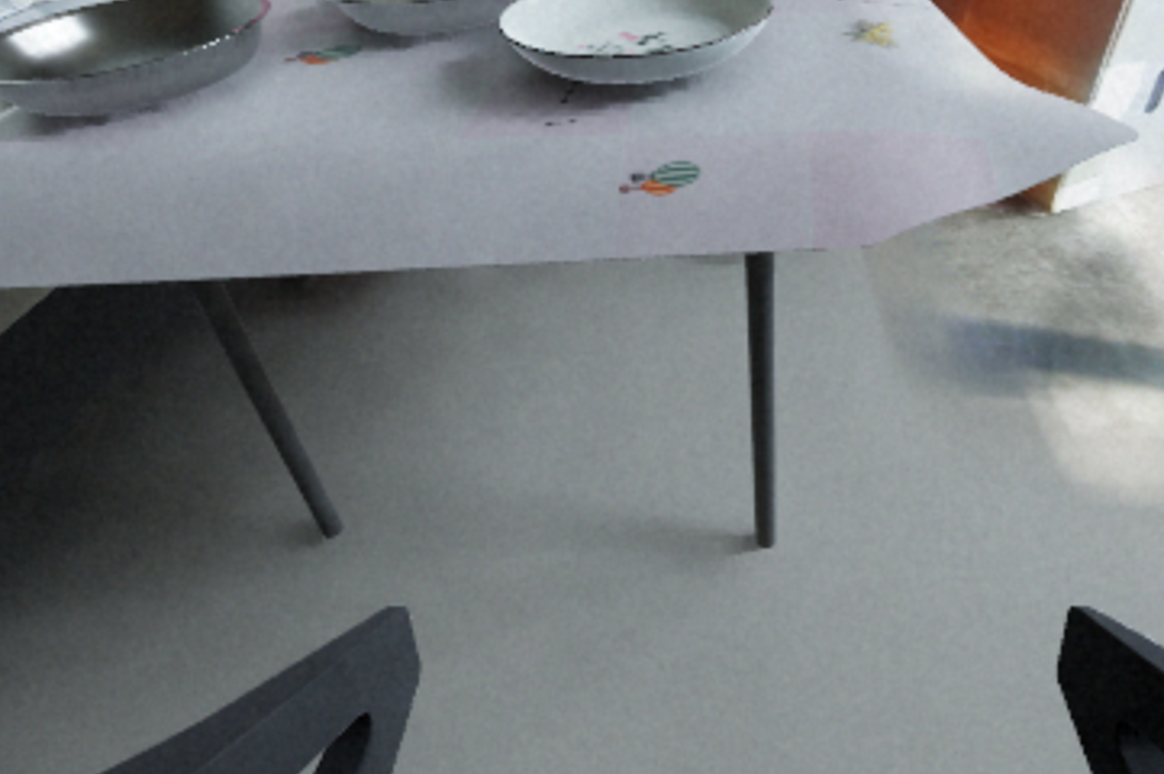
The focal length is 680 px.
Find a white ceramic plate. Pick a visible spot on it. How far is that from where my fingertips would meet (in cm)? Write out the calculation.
Where the fingertips would meet: pixel (728, 637), depth ≈ 10.5 cm
White ceramic plate: pixel (636, 14), depth ≈ 50.5 cm
Forward = object depth - fingertip depth = 50.5 - 10.5 = 40.0 cm
Right of the fingertips ≈ -3.8 cm
Down from the fingertips ≈ -28.0 cm
Distance = sqrt(forward^2 + right^2 + down^2) = sqrt(40.0^2 + (-3.8)^2 + (-28.0)^2) = 49.0 cm
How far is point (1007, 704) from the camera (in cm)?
57.1
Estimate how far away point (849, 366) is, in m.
0.88
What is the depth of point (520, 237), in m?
0.34
